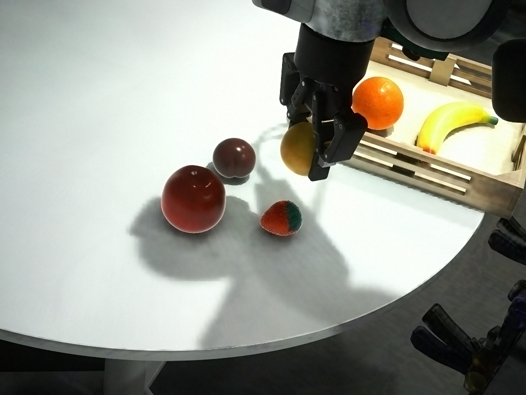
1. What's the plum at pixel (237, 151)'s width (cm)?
5.3 cm
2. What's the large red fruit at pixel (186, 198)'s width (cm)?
7.3 cm
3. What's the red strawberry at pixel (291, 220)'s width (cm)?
4.3 cm
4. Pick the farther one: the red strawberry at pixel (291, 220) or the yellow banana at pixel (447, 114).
The yellow banana
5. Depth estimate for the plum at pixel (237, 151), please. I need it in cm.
107.4 cm
